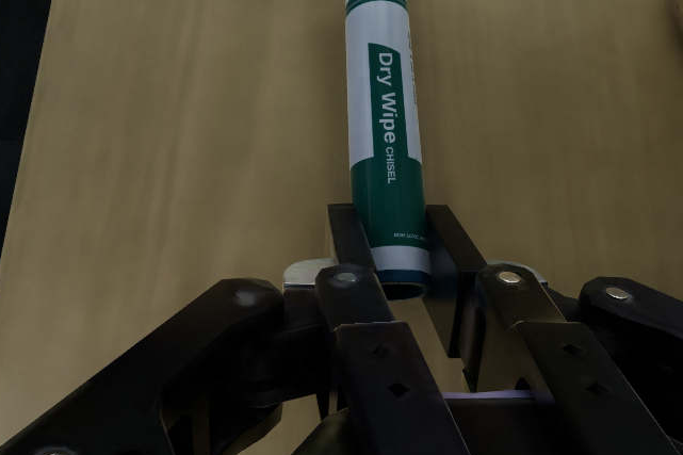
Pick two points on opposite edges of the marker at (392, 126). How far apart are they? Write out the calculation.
True size ≈ 1.8 cm
Endpoints: (348, 130), (418, 124)
Size in pixels = √((418 − 348)² + (130 − 124)²) = 70 px
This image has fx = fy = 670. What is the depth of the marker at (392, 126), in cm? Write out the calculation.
Depth = focal length × true size ÷ size in pixels = 670 × 1.8 ÷ 70 = 17.2 cm
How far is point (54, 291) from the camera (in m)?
0.201
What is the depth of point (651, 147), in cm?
22.1
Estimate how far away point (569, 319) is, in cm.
12.5
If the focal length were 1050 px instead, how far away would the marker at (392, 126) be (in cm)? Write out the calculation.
Depth = focal length × true size ÷ size in pixels = 1050 × 1.8 ÷ 70 = 27.0 cm
